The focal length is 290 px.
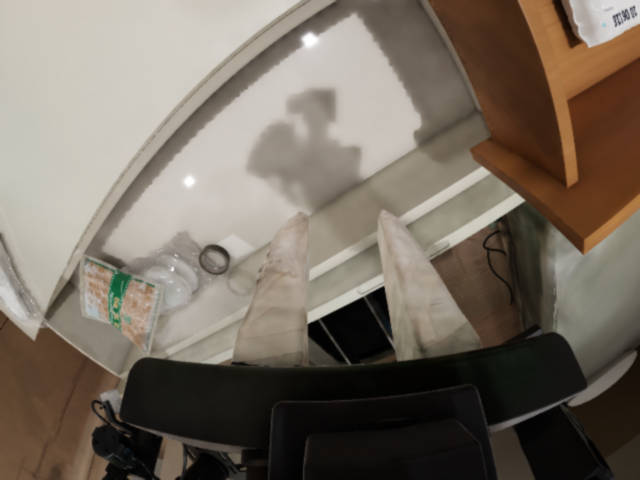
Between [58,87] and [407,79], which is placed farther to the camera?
[407,79]

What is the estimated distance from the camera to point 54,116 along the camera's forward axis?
0.188 meters

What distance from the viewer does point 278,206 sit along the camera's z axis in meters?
0.488

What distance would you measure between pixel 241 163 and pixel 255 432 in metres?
0.443

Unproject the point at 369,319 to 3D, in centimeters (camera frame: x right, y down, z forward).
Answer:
(16.6, 26.7, 93.0)

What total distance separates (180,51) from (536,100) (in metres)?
0.257

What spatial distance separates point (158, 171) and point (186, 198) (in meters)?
0.072

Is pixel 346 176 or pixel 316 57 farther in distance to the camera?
pixel 346 176

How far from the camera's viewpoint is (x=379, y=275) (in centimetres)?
31.8

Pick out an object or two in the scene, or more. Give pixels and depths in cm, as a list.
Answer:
- black ring (223, 253): 52.2 cm
- clear plastic bag (176, 259): 52.5 cm

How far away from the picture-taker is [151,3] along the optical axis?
5.86 inches

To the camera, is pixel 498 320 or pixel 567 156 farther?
pixel 498 320

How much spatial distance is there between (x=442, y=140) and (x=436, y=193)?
0.433ft

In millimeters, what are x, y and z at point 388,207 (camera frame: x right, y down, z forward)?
(90, -43, 368)

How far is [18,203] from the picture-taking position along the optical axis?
23.6 centimetres

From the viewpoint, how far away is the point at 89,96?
185 millimetres

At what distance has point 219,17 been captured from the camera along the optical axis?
0.545 ft

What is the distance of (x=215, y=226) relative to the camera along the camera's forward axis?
1.658 feet
